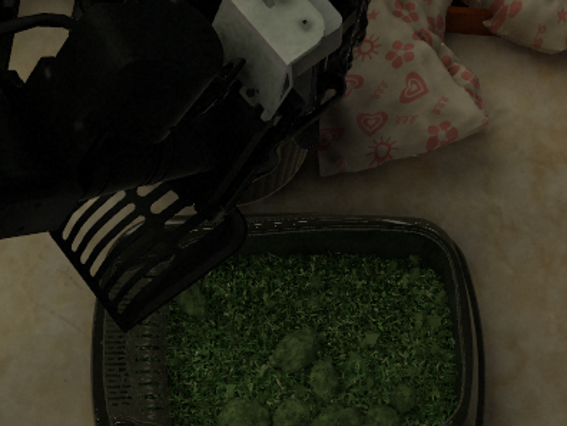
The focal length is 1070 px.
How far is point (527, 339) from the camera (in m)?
1.080
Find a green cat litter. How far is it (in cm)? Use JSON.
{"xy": [383, 320], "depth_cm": 105.8}
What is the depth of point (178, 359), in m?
1.032
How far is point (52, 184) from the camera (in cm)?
54.3
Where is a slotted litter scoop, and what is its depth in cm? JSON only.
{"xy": [205, 258], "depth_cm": 70.2}
